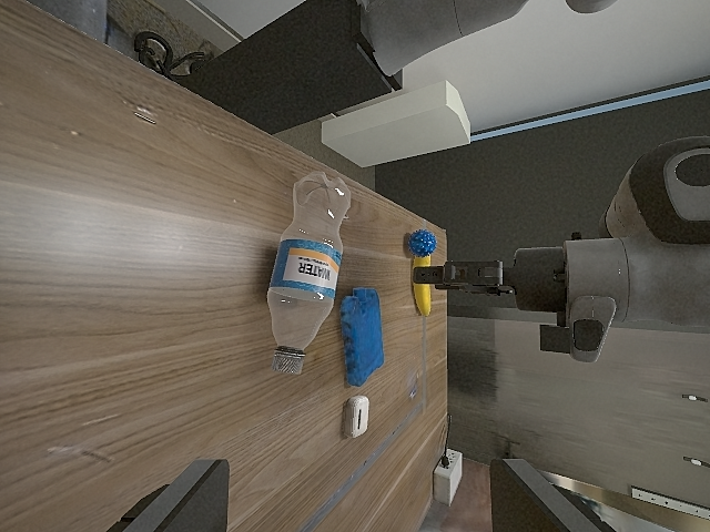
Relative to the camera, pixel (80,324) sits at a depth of 19 cm.
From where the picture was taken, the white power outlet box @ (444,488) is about 76 cm away.
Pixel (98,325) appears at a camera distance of 20 cm.
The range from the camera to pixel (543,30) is 132 cm.
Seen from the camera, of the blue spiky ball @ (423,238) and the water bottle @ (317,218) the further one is the blue spiky ball.
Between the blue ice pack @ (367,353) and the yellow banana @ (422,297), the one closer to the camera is the blue ice pack.
